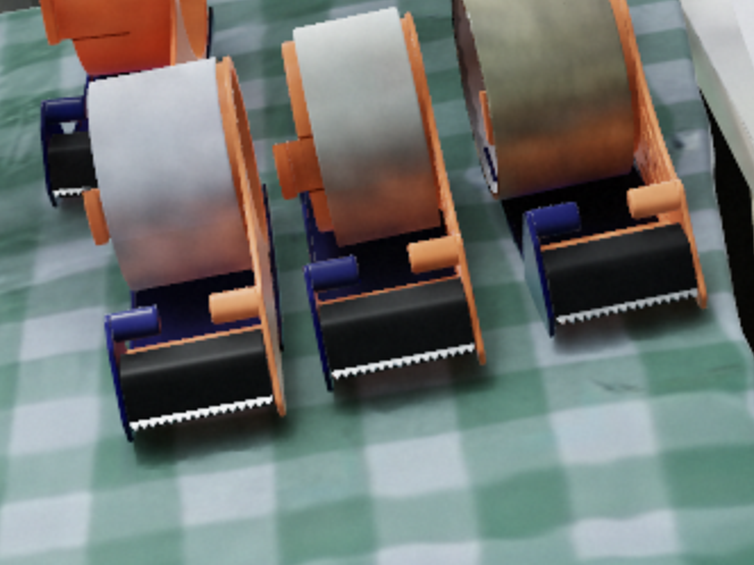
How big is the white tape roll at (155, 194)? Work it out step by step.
Physical span ≈ 8.0 cm
Edges: (149, 70), (184, 281)
Span in pixels = √((184 − 149)² + (281 − 70)²) = 214 px
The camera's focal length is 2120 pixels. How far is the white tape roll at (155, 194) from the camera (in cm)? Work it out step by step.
Depth = focal length × physical span / span in pixels = 2120 × 8.0 / 214 = 79.3 cm
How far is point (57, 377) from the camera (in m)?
0.794
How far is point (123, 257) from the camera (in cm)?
78.3
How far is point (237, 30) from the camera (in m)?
1.009
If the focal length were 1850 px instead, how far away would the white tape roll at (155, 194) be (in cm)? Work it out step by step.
Depth = focal length × physical span / span in pixels = 1850 × 8.0 / 214 = 69.2 cm
